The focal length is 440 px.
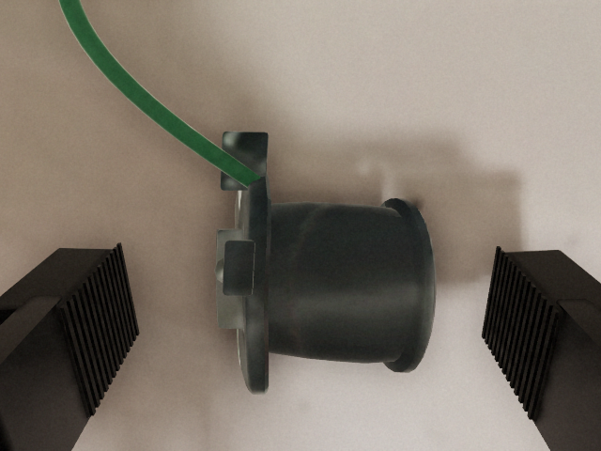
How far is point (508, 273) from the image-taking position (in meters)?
0.06

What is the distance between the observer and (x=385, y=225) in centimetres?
7.0

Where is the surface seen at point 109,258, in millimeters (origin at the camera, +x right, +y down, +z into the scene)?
(-27, 5, 64)

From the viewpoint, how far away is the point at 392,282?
66mm

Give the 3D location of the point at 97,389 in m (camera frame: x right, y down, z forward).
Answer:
(-0.028, 0.022, 0.061)

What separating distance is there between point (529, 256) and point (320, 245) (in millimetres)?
30

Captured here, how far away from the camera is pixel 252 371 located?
0.06 m

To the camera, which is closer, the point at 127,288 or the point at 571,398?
the point at 571,398

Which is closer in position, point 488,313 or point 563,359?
point 563,359

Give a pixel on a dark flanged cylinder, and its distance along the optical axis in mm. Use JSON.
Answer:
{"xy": [272, 286], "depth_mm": 64}

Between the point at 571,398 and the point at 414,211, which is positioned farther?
the point at 414,211

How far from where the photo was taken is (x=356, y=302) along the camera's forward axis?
66 mm

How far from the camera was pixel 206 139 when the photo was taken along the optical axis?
6.2 cm

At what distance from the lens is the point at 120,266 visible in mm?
68

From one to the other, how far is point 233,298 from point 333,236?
1.9cm

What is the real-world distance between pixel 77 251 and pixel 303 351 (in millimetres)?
37

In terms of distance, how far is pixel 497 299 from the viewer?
0.07 m
